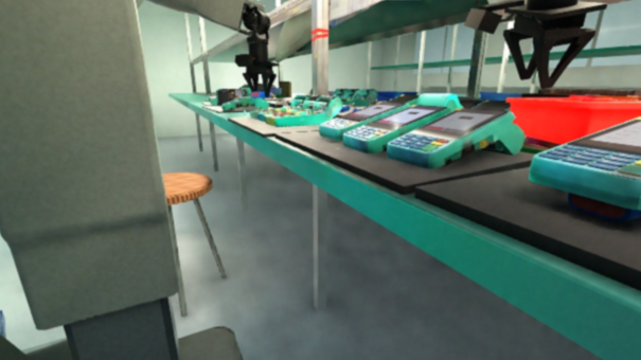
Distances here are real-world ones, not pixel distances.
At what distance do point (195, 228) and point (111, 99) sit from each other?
1809 millimetres

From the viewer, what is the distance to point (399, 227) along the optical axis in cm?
26.9

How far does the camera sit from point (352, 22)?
5.110 feet

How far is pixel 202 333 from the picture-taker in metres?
0.826

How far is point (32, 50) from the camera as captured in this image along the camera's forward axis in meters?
0.302

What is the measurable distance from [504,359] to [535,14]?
3.574 feet

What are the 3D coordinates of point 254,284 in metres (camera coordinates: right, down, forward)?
(-0.301, 0.480, 1.434)

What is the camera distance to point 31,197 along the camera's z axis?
12.96 inches

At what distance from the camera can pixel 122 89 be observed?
1.119 feet

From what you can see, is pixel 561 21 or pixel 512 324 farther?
pixel 512 324

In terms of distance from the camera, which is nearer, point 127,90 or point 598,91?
point 127,90

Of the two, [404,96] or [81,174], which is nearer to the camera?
[81,174]

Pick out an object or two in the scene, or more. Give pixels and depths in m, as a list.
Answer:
- grey metal post (316, 42): 0.977 m
- stool (183, 189): 1.195 m
- teal payment terminal (628, 161): 0.191 m

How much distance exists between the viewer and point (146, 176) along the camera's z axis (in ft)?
1.223

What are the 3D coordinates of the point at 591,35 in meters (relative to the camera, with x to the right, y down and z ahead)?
(0.338, -0.180, 0.382)

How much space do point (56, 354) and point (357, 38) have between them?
2.051 meters

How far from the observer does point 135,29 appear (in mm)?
335

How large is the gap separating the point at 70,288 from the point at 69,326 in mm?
72
